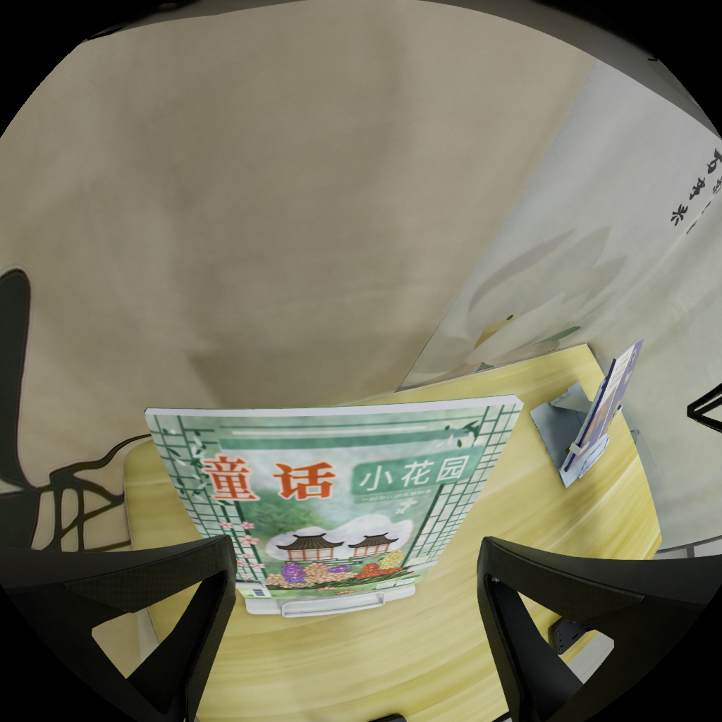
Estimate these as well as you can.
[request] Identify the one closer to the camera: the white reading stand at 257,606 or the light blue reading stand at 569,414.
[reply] The white reading stand.
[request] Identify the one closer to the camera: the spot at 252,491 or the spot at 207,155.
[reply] The spot at 207,155.
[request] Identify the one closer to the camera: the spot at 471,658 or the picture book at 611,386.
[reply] The spot at 471,658.
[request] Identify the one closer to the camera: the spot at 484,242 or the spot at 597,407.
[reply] The spot at 484,242.
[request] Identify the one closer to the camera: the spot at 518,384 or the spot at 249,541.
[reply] The spot at 249,541.
